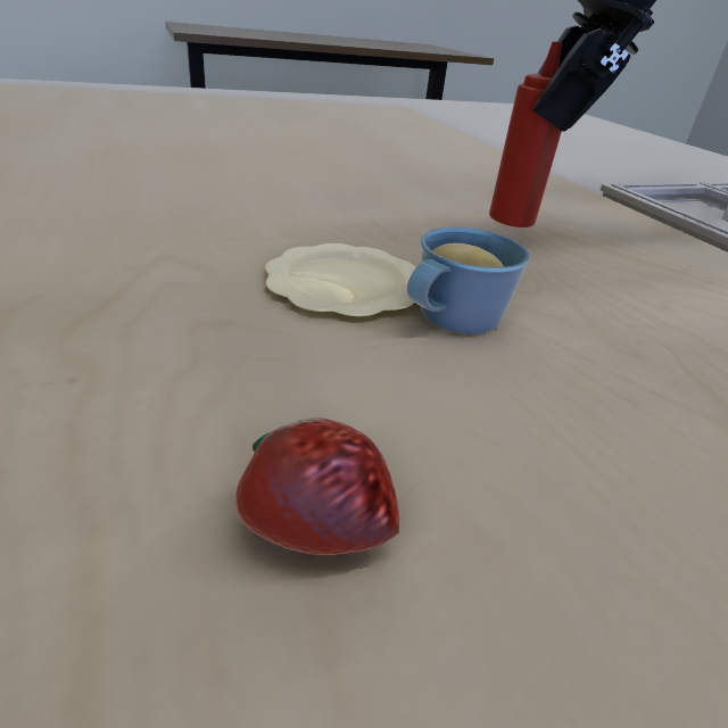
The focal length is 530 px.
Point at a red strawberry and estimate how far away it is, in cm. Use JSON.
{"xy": [339, 476], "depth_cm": 14.4}
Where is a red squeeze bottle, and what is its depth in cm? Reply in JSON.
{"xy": [543, 140], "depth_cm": 33.7}
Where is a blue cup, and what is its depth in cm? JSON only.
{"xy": [491, 288], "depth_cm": 26.3}
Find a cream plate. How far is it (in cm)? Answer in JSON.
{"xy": [386, 284], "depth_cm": 31.9}
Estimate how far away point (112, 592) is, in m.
0.147
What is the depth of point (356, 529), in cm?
14.6
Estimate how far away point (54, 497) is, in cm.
17.1
